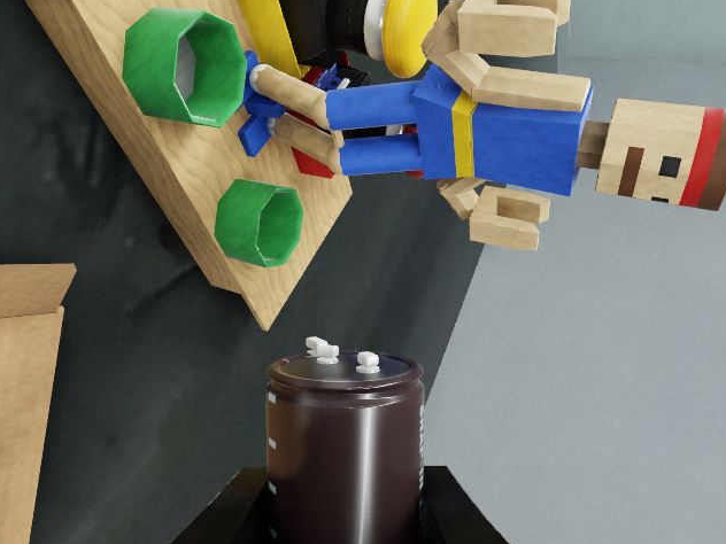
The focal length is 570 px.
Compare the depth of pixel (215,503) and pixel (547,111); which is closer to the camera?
pixel (215,503)
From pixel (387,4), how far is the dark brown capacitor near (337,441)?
17.3 centimeters
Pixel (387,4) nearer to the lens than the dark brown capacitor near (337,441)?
no
